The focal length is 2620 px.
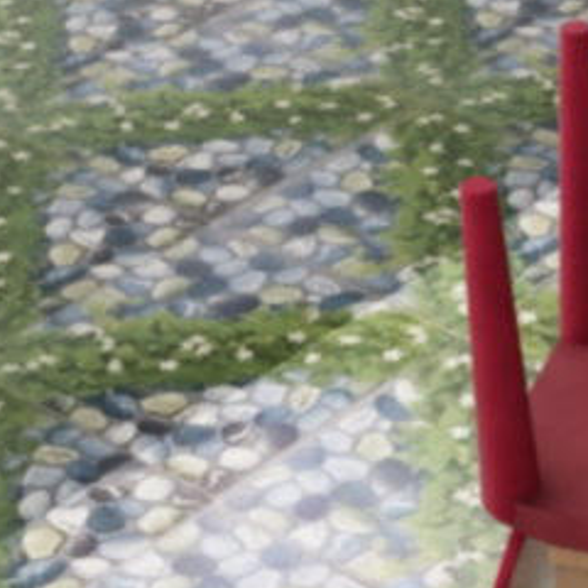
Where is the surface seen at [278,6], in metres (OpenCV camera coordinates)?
(-0.022, -0.401, 3.644)

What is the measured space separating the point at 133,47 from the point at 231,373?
2.696ft

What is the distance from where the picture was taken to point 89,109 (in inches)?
134.32

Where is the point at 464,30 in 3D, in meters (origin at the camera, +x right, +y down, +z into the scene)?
(0.231, -0.358, 3.550)

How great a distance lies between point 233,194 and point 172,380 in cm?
40.7

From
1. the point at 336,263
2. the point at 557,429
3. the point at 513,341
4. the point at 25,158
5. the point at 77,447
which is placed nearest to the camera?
the point at 513,341

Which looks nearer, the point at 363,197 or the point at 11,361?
the point at 11,361

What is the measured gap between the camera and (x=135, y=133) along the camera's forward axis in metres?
3.348

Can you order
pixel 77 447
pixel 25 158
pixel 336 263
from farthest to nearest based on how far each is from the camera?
pixel 25 158, pixel 336 263, pixel 77 447

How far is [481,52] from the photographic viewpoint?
349.1 cm

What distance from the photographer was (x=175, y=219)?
124.34 inches

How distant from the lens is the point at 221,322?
2957mm

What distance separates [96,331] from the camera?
116.29 inches

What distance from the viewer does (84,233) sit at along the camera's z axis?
3.140m

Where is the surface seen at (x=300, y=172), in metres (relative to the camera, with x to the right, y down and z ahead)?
(0.008, -0.150, 3.239)

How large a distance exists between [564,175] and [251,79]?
141.0 centimetres

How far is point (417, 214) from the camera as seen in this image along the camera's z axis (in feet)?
10.293

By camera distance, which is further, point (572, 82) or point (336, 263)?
point (336, 263)

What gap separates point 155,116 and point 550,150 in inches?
20.37

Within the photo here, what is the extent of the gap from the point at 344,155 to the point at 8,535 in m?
0.830

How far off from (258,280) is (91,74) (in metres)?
0.588

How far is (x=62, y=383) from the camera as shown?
2869mm

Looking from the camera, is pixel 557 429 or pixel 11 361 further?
pixel 11 361
